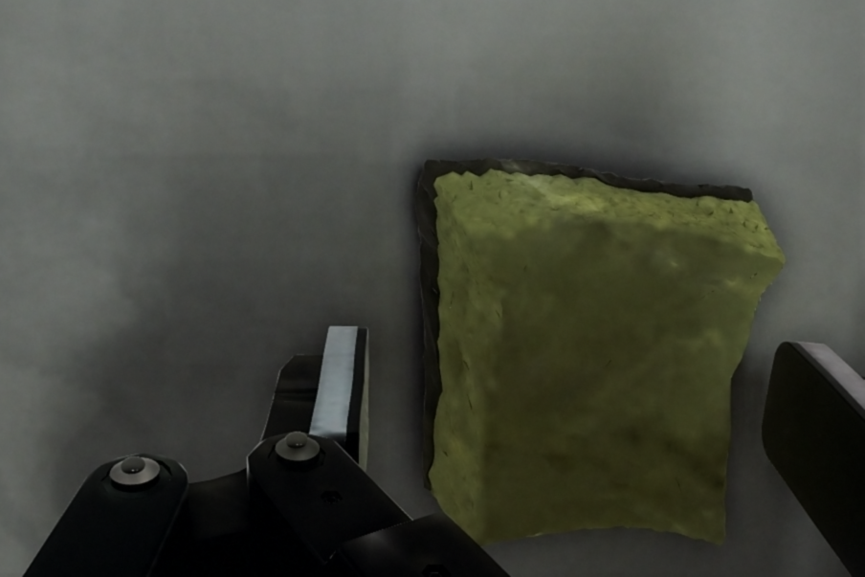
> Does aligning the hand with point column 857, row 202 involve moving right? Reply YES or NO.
YES
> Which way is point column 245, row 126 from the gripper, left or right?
Left!
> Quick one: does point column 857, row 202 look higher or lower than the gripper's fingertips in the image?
Point column 857, row 202 is higher in the image.
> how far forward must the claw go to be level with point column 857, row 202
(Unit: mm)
Something like 11 mm.
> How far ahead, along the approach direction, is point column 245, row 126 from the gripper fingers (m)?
0.010 m.
